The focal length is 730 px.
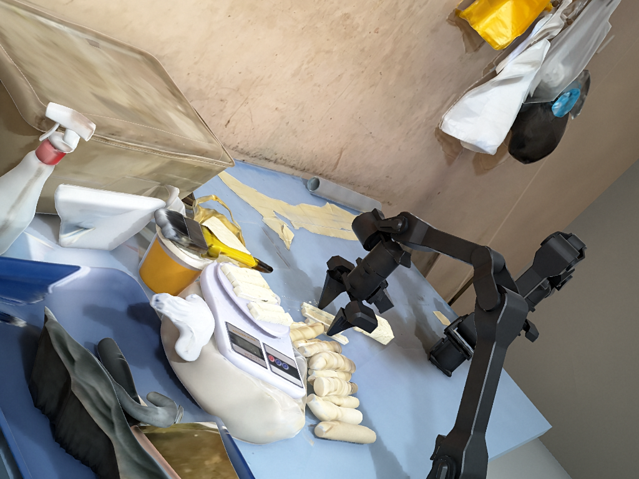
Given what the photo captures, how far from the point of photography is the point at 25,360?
2.737ft

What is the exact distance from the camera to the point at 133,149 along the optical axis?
1.041 metres

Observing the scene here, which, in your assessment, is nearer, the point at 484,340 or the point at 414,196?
the point at 484,340

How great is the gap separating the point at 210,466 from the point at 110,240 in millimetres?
391

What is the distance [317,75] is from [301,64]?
0.077 metres

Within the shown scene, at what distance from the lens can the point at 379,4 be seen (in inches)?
65.62

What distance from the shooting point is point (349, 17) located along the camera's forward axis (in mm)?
1640

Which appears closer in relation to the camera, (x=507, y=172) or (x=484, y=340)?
(x=484, y=340)

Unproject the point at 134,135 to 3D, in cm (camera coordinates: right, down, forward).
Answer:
(-26.7, -15.1, 104.9)

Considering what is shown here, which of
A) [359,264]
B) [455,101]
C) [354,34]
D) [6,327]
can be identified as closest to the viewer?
[6,327]

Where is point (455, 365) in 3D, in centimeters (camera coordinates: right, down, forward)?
(31.0, 28.7, 166.3)

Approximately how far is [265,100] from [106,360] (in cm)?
93.0

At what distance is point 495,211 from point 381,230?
6.543ft

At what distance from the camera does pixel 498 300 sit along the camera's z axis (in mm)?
1120

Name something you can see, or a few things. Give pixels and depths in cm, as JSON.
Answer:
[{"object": "white kitchen scale", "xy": [259, 352], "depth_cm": 100.4}, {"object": "dark grey cloth", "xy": [73, 367], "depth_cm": 75.3}, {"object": "cut dough sheet", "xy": [337, 214], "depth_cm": 200.0}, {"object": "yellow handled brush", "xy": [192, 230], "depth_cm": 110.8}]

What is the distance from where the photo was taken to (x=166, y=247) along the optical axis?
3.530 feet

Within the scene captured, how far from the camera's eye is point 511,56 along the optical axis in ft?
7.012

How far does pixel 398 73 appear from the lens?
6.338 feet
